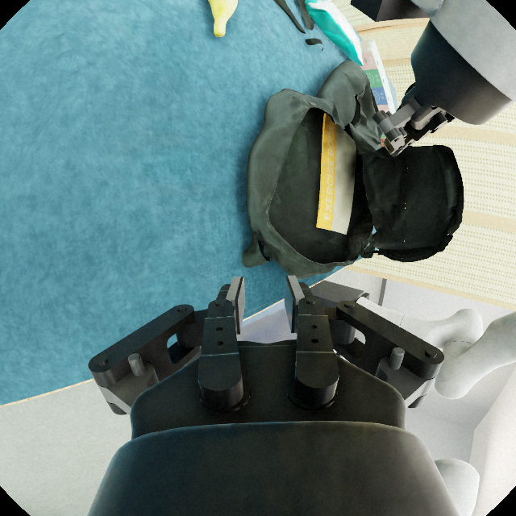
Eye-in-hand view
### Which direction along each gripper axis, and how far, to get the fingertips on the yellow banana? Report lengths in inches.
1.9 to the left / 11.0 up / 3.6 forward

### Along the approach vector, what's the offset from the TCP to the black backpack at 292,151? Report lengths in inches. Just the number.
7.9

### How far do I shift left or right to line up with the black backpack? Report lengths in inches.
1.7 to the right

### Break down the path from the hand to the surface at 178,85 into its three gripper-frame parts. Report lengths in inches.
3.3 to the left / 7.0 up / 3.2 forward

